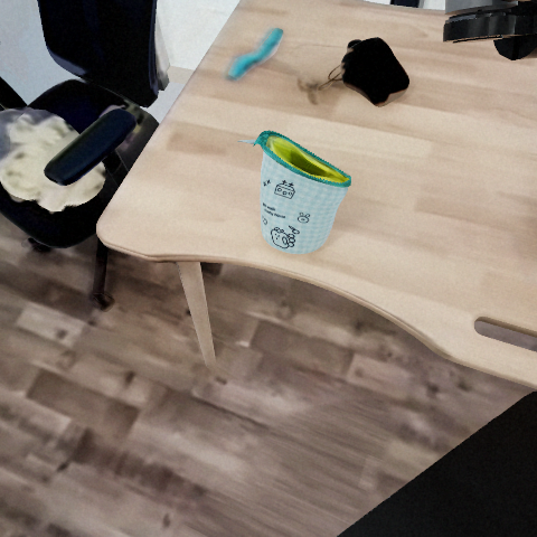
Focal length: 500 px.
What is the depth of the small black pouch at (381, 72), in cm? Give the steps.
Real size: about 14.1 cm
Edges: (341, 61), (409, 80)
Size in pixels = sqrt((409 - 341)^2 + (80 - 61)^2) = 71 px
Distance from the camera = focal length * real size / size in pixels = 500 * 14.1 / 71 = 99.3 cm
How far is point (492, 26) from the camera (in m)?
0.539
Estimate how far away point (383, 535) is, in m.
0.908
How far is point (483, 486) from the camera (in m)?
0.924
